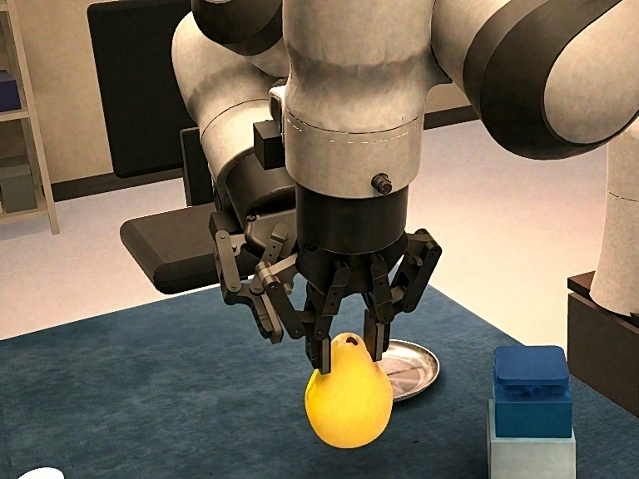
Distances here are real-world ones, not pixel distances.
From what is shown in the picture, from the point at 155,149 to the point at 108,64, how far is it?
232 mm

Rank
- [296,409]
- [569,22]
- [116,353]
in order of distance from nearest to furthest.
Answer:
1. [569,22]
2. [296,409]
3. [116,353]

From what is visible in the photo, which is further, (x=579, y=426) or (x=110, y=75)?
(x=110, y=75)

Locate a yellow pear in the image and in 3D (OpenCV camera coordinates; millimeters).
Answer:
(344, 399), at (18, 120, 672)

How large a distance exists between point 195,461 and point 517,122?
21.55 inches

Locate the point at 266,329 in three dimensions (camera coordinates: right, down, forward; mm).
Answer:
(-43, 73, 725)

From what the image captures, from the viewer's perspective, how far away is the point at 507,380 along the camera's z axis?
740 mm

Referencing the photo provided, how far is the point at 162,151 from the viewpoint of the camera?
2.206 meters

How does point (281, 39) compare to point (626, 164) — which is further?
point (626, 164)

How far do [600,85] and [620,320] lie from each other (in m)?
0.703

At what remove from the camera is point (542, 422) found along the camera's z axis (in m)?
0.747

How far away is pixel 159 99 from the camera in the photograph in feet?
7.101

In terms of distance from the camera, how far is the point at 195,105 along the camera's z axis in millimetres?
829

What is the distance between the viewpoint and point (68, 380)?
1.056m

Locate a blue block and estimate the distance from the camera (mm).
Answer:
(547, 397), 747 mm

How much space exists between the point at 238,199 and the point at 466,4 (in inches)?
13.47

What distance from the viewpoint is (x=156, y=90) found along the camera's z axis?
215.5 centimetres

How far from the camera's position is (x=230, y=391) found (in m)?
1.001

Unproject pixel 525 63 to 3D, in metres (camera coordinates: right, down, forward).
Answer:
(0.101, -0.087, 0.443)
